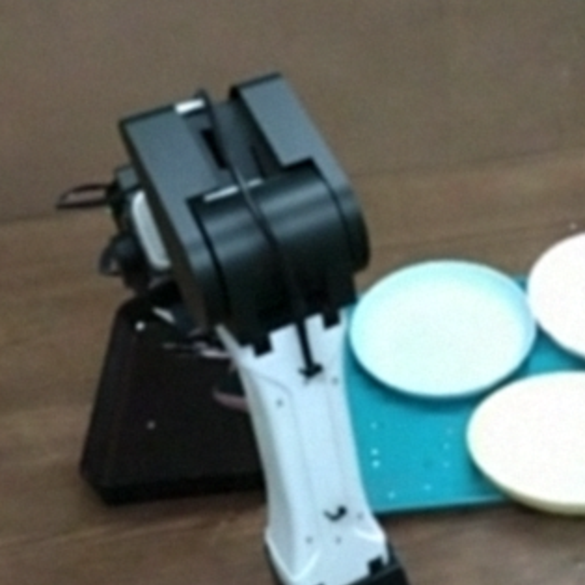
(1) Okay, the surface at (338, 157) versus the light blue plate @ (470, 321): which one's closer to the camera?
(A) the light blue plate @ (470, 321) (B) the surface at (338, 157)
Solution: (A) the light blue plate @ (470, 321)
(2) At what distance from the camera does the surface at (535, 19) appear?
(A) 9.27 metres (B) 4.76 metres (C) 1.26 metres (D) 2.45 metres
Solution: (C) 1.26 metres
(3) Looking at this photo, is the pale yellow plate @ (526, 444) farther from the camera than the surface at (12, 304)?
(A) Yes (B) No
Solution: (B) No
